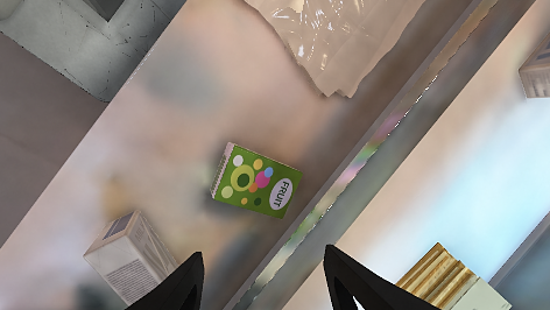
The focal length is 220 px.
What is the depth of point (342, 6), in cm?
24.9
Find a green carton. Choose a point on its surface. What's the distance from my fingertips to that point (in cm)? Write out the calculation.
Where the fingertips would meet: at (263, 259), depth ≈ 11.0 cm
Green carton: at (258, 171), depth ≈ 24.8 cm
Forward = object depth - fingertip depth = 24.8 - 11.0 = 13.8 cm
Right of the fingertips ≈ -0.5 cm
Down from the fingertips ≈ -5.2 cm
Distance = sqrt(forward^2 + right^2 + down^2) = sqrt(13.8^2 + (-0.5)^2 + (-5.2)^2) = 14.8 cm
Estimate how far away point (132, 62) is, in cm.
64.1
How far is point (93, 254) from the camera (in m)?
0.194
